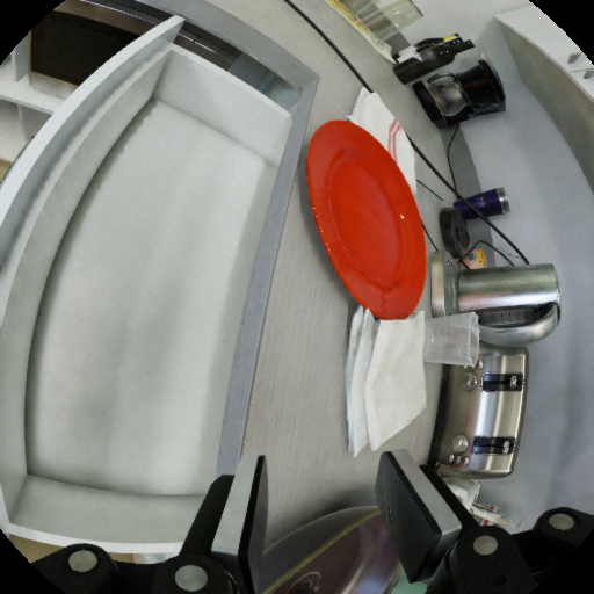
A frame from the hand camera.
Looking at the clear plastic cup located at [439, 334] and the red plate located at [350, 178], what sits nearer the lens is the red plate.
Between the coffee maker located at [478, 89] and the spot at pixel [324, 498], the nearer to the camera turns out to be the spot at pixel [324, 498].
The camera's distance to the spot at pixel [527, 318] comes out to 35 cm.
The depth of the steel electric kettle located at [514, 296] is 37 cm.
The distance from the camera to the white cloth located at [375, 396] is 25 cm.
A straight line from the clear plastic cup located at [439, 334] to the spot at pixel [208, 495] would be 36 cm long.
